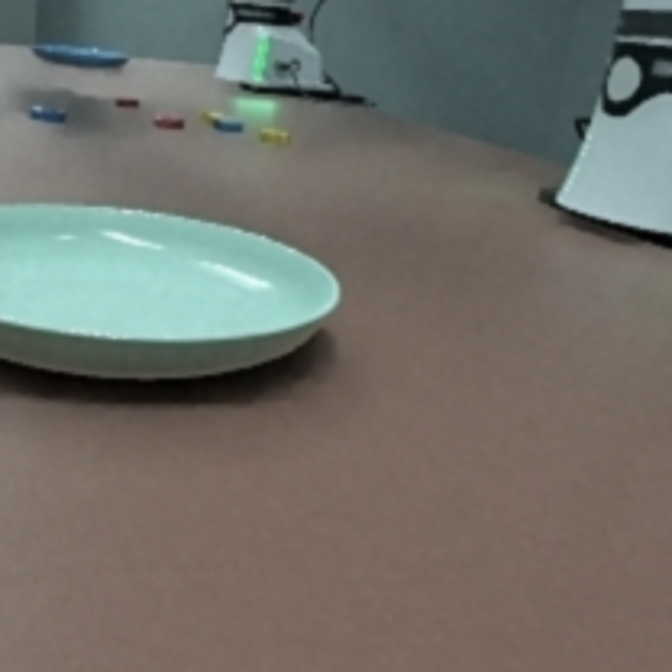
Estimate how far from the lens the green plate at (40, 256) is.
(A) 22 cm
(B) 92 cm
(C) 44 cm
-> (C) 44 cm
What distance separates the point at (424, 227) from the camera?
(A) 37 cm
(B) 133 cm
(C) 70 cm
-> (C) 70 cm
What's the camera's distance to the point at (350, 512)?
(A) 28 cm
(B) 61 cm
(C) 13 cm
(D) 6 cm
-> (A) 28 cm
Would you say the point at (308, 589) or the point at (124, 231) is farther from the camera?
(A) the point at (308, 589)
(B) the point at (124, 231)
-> (B) the point at (124, 231)
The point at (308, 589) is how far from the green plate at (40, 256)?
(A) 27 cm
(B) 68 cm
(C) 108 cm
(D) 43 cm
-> (A) 27 cm
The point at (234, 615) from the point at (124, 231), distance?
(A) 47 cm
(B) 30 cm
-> (B) 30 cm
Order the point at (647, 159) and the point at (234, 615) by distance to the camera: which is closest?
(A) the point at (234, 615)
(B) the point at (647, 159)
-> (A) the point at (234, 615)
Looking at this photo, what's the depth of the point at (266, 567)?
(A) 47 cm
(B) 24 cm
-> (B) 24 cm
